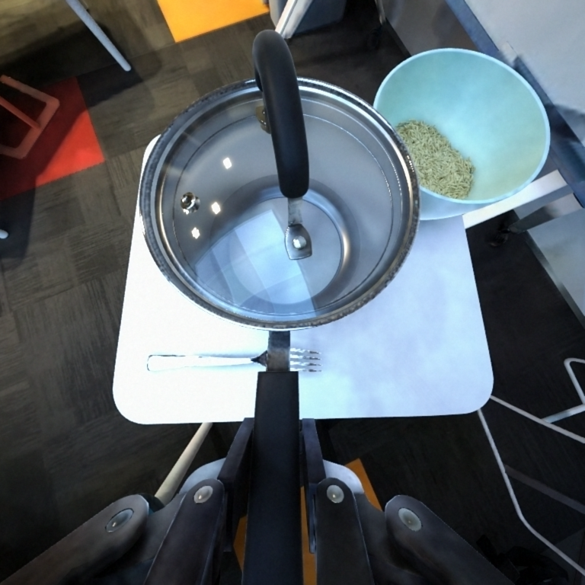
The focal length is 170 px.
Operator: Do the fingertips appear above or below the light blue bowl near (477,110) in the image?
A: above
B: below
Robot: B
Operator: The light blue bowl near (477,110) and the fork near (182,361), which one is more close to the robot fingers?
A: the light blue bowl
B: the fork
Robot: B
